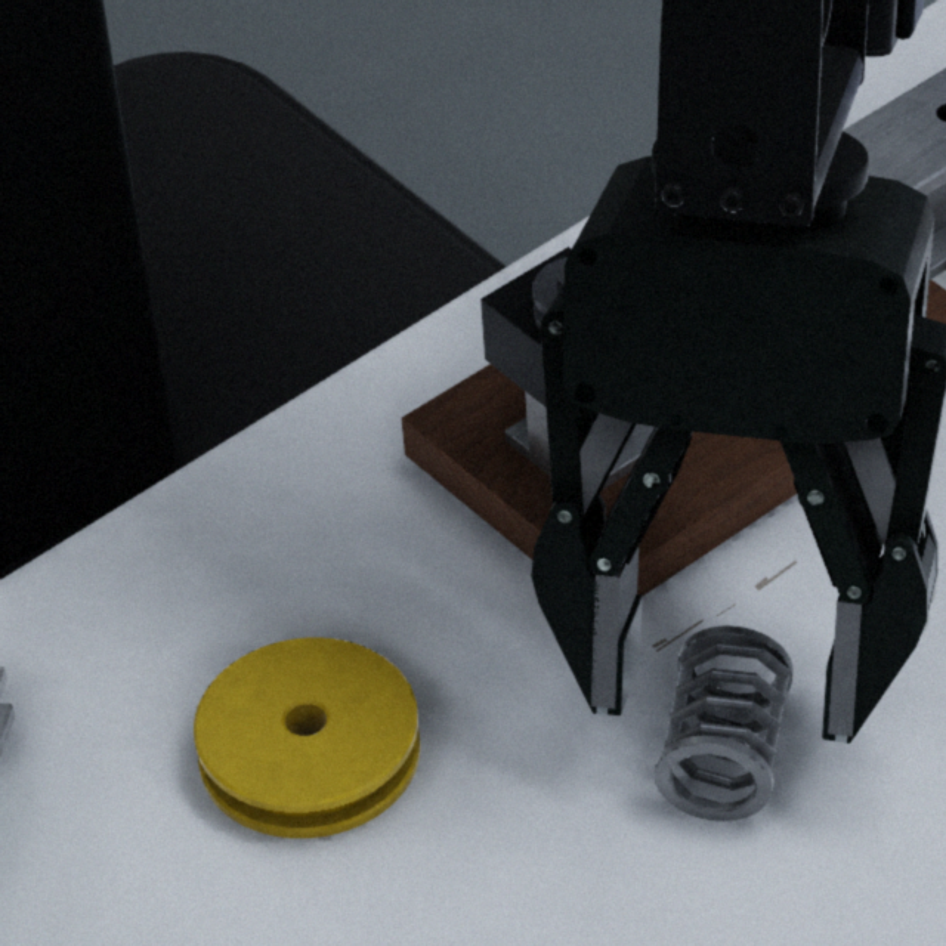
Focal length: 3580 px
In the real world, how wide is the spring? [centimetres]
I'd estimate 2.7 centimetres.
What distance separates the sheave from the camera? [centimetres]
Looks like 89.2 centimetres.
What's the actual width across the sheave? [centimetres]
I'd estimate 5.5 centimetres.
